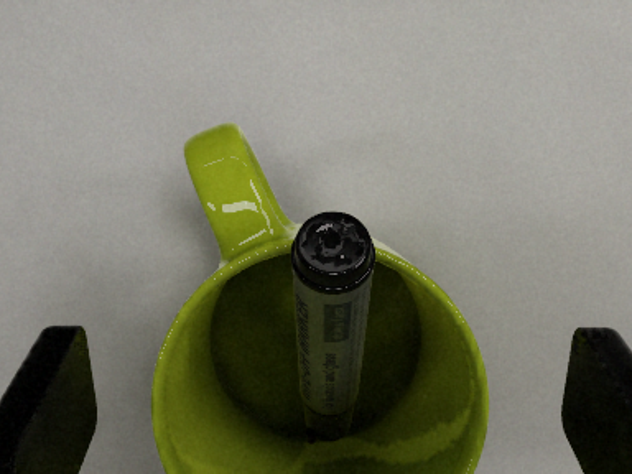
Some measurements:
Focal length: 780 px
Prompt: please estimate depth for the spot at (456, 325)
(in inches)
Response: 7.6

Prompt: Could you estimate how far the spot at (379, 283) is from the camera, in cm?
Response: 28.0

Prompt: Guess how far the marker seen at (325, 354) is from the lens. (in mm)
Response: 201

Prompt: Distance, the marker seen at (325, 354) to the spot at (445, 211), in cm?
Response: 10.4

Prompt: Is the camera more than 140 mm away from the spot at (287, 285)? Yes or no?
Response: yes

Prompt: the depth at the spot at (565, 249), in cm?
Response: 28.7

